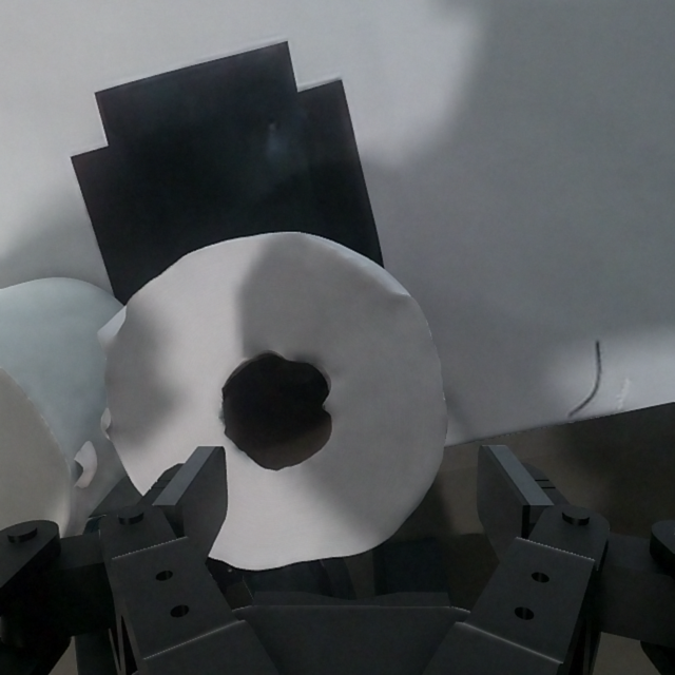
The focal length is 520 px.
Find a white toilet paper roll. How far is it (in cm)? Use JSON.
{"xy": [170, 358], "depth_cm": 19.2}
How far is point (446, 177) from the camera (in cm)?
27.7
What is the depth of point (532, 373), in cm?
29.5
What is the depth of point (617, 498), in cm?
109.6
